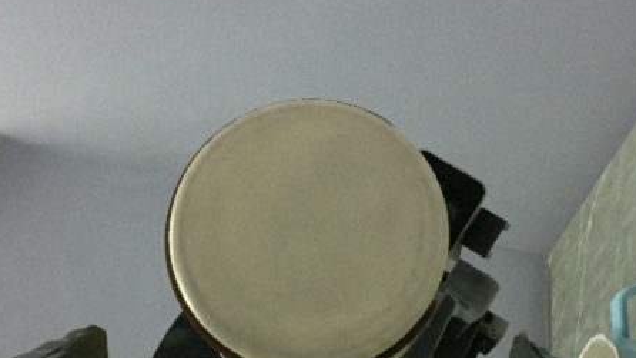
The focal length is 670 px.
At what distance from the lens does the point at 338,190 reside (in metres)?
0.154

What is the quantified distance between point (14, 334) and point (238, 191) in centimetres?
81.7

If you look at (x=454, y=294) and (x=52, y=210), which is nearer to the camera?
(x=454, y=294)

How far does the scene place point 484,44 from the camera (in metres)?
0.672

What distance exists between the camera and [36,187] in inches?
39.74

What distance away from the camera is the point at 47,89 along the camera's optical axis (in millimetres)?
914

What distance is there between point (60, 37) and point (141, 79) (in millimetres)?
105

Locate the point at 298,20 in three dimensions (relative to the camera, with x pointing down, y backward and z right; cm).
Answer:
(-16.6, -70.8, -2.0)

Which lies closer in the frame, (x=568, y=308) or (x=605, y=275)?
(x=605, y=275)

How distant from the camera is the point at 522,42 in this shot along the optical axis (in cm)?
65.8

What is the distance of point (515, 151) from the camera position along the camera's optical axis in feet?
2.572

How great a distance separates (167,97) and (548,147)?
0.474m

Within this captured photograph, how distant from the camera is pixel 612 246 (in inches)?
27.36

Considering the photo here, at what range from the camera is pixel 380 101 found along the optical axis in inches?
30.51

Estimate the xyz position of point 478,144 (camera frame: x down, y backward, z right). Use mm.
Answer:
(-41, -791, 191)

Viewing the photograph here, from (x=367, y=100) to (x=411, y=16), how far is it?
0.448 feet

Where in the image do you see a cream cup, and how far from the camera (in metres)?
(301, 315), 0.145 metres

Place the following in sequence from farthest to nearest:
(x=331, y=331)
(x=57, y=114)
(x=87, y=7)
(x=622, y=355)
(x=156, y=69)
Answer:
(x=57, y=114)
(x=156, y=69)
(x=87, y=7)
(x=622, y=355)
(x=331, y=331)
